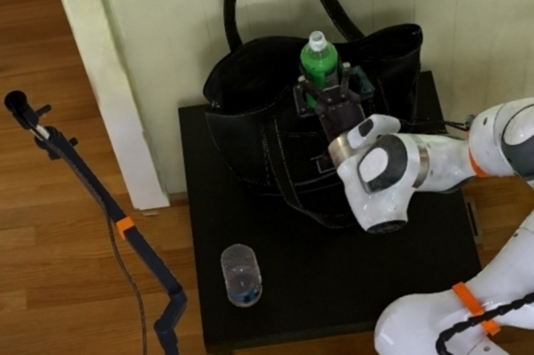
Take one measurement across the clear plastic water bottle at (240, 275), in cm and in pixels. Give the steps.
Real size ~ 6.7 cm
Endpoints: (225, 279), (260, 271)
Size in the image = sqrt((260 - 225)**2 + (279 - 271)**2) = 36 px
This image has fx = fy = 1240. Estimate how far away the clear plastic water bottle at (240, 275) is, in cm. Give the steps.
Depth = focal length * real size / size in the image = 1240 * 6.7 / 36 = 230.8 cm
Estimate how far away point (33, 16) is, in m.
3.464
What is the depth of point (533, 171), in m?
1.645
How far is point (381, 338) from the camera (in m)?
1.614
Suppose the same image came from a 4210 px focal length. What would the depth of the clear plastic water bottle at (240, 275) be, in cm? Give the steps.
Depth = focal length * real size / size in the image = 4210 * 6.7 / 36 = 783.5 cm
